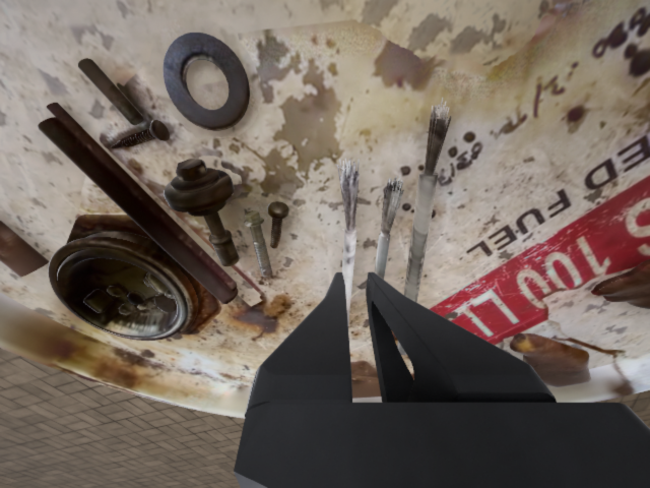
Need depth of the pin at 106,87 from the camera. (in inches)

3 inches

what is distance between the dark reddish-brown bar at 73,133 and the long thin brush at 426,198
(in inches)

6 inches

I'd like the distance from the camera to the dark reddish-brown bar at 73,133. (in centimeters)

9 centimeters

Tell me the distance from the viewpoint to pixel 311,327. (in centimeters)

7 centimeters

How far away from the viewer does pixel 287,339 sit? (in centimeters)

6 centimeters

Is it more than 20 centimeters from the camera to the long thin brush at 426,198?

no

